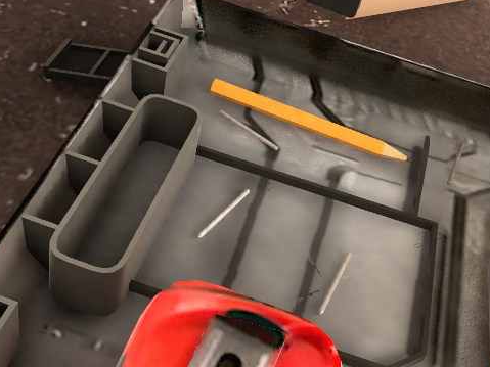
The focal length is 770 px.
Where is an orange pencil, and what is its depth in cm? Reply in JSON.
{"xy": [309, 125], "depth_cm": 36.8}
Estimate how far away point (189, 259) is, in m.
0.302
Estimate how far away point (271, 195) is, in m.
0.336
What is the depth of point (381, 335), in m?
0.295
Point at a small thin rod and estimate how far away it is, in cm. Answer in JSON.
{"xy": [325, 304], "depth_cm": 29.8}
